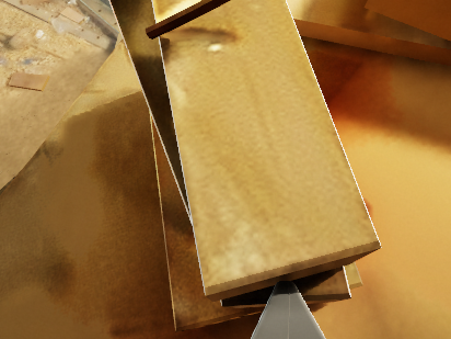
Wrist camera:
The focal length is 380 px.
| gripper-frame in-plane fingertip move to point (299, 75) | Right by 0.4 cm / up by 5.9 cm |
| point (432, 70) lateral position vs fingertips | Right by 10.2 cm |
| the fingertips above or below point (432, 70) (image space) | Below |
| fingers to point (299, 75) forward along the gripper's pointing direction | 2.4 cm |
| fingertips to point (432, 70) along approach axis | 16.9 cm |
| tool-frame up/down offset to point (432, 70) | Up by 3.4 cm |
